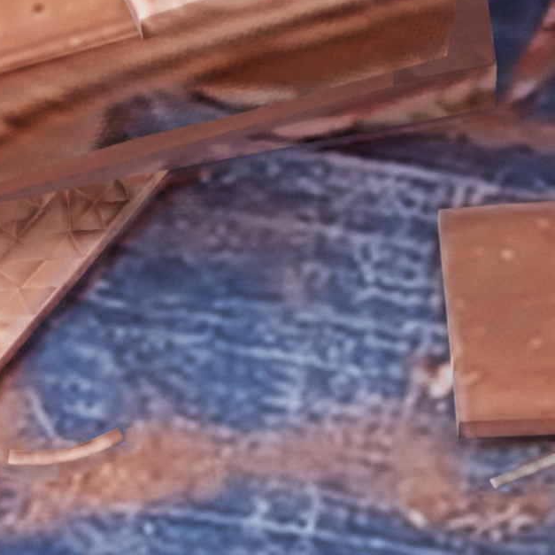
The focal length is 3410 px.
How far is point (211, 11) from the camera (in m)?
0.850
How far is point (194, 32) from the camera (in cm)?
85.9
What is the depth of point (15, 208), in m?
0.958
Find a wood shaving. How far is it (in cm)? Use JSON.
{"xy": [14, 457], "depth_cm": 91.4}
